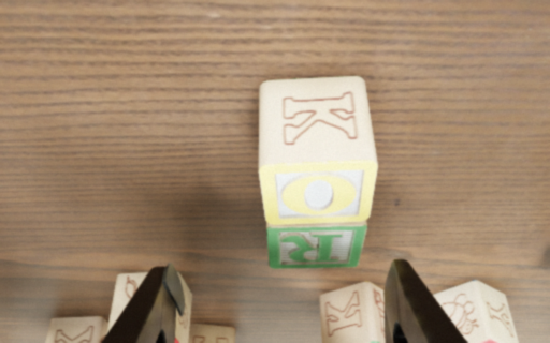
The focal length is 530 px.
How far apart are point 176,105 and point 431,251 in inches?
5.42

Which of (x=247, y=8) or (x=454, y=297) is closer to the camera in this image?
(x=247, y=8)

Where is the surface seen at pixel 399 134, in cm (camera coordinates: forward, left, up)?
(16.9, -4.0, 1.2)

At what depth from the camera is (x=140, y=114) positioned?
6.30 inches

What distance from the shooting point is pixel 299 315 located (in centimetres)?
29.7

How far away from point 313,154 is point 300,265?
0.057m

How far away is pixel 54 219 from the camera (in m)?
0.209

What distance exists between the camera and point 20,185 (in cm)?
19.0

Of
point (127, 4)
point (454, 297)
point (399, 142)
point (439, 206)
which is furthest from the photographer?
point (454, 297)

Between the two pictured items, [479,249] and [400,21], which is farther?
[479,249]

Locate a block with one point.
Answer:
(331, 139)

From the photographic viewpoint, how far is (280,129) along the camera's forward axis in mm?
137

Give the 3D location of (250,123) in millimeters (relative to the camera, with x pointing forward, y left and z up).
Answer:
(164, 8, 15)

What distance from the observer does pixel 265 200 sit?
0.143 metres

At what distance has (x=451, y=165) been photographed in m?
0.183

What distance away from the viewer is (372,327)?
0.245 metres

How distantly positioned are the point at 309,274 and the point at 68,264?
112 mm

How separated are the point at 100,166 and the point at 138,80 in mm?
46
